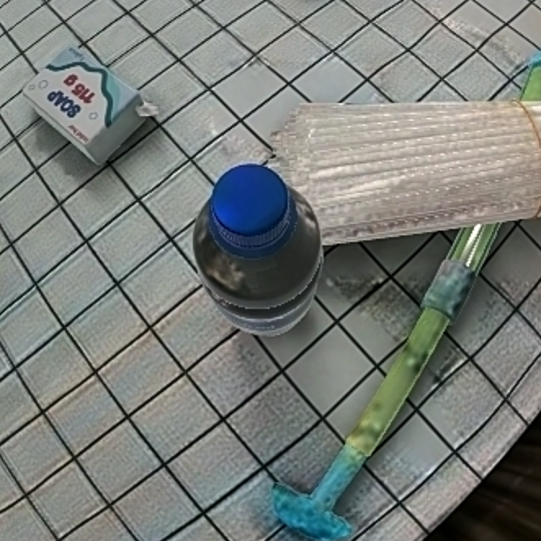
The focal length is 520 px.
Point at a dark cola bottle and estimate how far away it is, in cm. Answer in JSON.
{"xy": [283, 270], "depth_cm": 19.2}
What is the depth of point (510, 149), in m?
0.26
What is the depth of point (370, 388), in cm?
29.3
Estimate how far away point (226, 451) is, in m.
0.29
